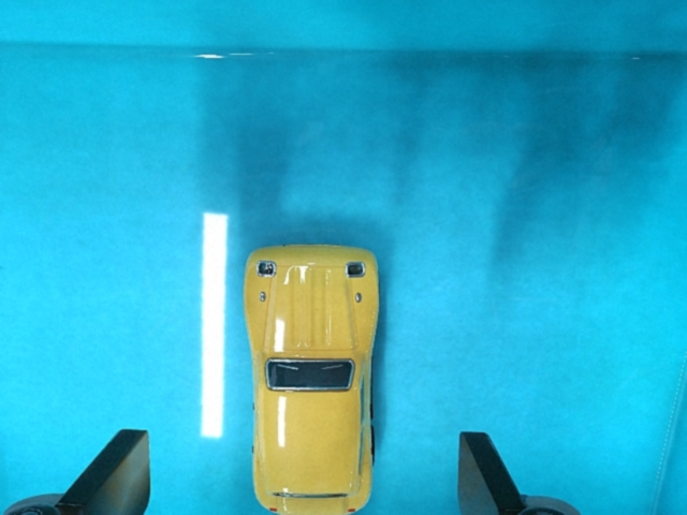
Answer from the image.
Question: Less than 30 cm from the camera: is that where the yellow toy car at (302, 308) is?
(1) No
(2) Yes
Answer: (2) Yes

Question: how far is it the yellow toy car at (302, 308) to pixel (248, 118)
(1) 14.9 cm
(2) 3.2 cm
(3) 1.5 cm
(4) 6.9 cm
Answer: (4) 6.9 cm

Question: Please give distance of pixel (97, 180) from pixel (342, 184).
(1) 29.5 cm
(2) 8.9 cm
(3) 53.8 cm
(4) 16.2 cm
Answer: (2) 8.9 cm

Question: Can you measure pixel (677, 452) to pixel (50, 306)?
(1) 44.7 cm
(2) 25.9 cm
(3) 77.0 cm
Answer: (2) 25.9 cm

